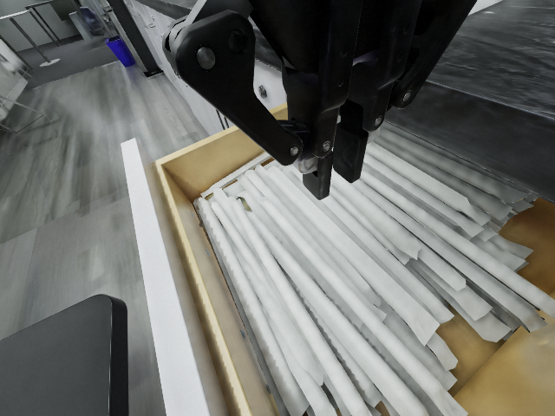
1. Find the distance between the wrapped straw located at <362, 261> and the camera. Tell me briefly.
Estimated at 18.7 cm.
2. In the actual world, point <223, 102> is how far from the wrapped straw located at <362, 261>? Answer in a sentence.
It comes to 17.7 cm.
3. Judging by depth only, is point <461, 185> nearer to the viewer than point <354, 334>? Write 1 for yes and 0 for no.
0
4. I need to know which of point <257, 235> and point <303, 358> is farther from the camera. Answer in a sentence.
The more distant is point <257, 235>.
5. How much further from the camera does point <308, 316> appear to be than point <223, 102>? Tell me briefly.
Around 9.8 cm deeper.
